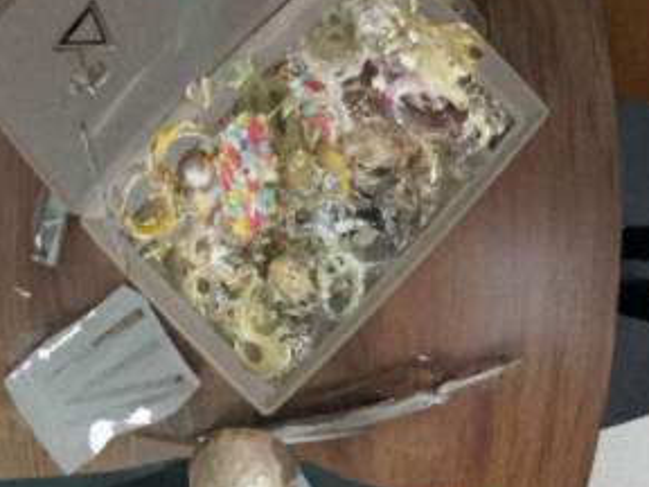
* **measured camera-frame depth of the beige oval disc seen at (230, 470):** 9.5 cm
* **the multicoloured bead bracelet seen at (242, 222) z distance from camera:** 13.0 cm
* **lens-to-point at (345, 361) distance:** 16.3 cm
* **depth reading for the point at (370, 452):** 16.4 cm
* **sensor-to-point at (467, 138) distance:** 15.0 cm
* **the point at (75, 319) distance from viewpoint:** 15.5 cm
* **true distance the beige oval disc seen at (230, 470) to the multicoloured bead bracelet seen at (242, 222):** 6.7 cm
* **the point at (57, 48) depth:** 13.6 cm
